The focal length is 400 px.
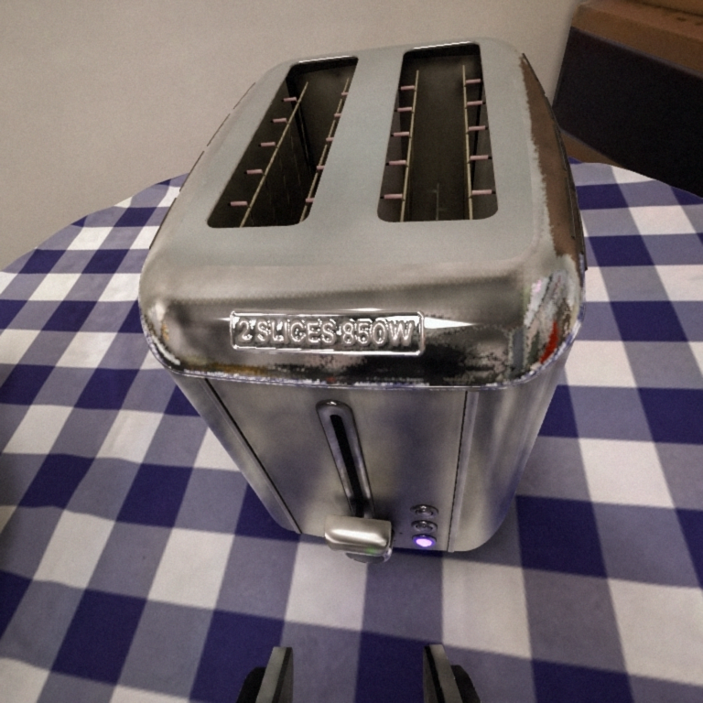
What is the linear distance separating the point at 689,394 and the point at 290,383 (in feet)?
0.938

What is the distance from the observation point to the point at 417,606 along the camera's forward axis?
0.220 metres

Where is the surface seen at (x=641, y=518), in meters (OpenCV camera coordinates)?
(0.165, 0.095, 0.230)

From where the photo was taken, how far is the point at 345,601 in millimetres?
226

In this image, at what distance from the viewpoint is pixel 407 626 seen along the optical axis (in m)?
0.215

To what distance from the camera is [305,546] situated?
0.246m

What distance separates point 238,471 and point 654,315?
330mm

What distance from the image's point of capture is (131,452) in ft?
0.993

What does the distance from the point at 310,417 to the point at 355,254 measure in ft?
0.176

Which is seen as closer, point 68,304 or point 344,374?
point 344,374

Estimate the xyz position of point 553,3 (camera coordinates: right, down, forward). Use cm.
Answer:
(32.5, -56.1, 64.9)

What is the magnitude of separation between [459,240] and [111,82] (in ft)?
1.982

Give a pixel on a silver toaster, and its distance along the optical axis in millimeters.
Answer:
(373, 299), 107 millimeters

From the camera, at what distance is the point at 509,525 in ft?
0.778

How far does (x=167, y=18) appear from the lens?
487 mm

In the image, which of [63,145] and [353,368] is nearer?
[353,368]

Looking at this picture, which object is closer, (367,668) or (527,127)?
(527,127)

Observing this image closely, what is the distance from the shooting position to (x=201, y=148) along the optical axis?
60.5cm
